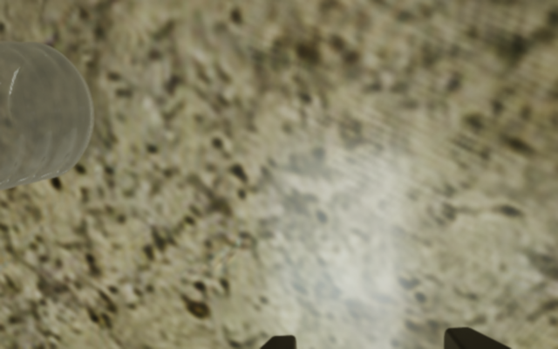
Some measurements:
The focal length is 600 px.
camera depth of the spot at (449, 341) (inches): 3.9
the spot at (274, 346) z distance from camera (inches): 3.8
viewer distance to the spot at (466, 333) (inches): 3.8
